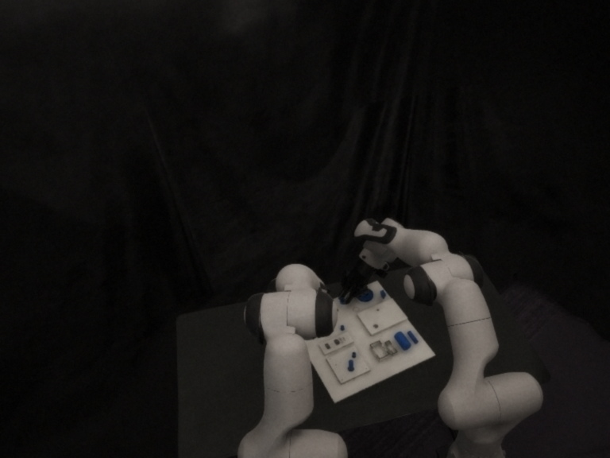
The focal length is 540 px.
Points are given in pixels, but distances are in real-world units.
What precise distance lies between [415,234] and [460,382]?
43.4 cm

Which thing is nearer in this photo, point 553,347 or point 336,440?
point 336,440

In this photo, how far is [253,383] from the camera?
1.812 meters

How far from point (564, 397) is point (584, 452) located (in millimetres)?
252

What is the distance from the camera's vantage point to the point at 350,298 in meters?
1.959

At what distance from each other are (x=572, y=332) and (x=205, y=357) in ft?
6.201

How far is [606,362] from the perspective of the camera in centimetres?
259.4

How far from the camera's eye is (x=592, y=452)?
2289mm

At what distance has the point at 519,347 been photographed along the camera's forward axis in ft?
6.007

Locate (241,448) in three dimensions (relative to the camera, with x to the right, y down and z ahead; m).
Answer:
(-0.148, 0.508, 1.253)

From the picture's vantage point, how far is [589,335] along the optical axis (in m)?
2.712

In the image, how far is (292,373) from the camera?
1.168 metres

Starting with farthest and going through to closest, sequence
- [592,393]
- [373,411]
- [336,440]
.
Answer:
1. [592,393]
2. [373,411]
3. [336,440]

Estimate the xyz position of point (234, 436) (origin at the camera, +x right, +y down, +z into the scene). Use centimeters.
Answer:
(-21.8, 64.4, 167.9)

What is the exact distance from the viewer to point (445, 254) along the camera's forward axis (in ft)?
4.906

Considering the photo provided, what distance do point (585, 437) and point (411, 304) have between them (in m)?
1.078

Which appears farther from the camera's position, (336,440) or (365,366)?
(365,366)

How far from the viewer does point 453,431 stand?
2.373 m

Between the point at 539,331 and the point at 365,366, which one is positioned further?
the point at 539,331

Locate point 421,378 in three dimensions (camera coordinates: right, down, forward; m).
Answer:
(0.382, 0.489, 1.777)

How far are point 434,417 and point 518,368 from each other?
2.628 feet

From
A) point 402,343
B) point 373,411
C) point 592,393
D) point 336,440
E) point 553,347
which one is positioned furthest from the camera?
point 553,347

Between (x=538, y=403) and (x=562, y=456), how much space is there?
1248 millimetres
